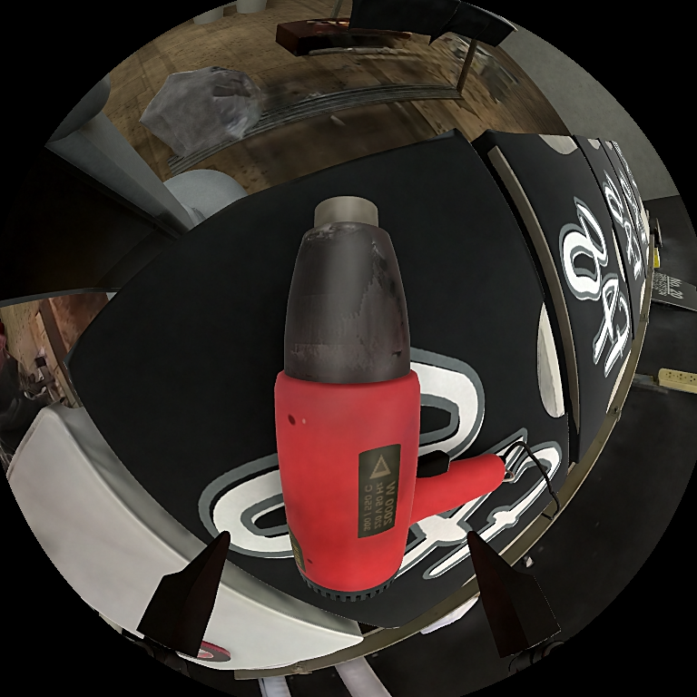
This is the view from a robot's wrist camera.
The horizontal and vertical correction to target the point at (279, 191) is 45 mm left and 158 mm up.
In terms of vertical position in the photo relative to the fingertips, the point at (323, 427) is further up.
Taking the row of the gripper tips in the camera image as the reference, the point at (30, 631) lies below it.
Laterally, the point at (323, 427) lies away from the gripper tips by 9 mm left.
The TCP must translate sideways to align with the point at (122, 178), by 214 mm left.
